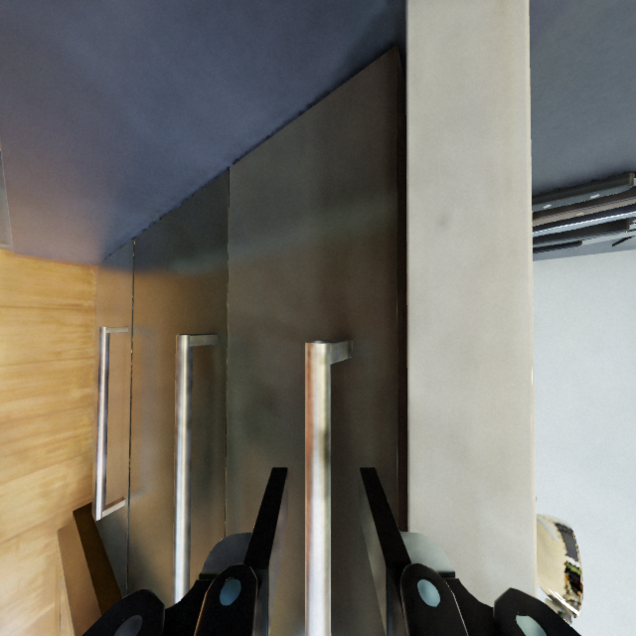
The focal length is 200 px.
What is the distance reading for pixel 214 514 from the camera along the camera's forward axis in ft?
0.685

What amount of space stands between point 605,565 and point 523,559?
33.35 inches

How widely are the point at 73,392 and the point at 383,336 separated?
0.866 m

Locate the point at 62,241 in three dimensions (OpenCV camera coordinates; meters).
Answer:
(-0.522, -0.155, 0.413)

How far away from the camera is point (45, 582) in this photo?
20.51 inches

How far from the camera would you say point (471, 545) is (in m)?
0.076

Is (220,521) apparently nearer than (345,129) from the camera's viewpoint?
No

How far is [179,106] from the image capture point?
15.1cm

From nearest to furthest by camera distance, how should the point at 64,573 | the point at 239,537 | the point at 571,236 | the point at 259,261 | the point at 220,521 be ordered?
the point at 239,537 < the point at 259,261 < the point at 220,521 < the point at 571,236 < the point at 64,573

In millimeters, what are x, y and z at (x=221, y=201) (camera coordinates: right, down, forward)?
(-101, -122, 211)

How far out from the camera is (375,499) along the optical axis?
0.074m

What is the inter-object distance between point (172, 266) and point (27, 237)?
1.267ft

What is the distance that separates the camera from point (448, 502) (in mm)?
80

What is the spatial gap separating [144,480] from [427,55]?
549 millimetres

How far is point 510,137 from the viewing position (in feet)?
0.235

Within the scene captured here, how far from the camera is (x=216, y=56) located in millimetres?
122

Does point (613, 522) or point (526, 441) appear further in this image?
point (613, 522)
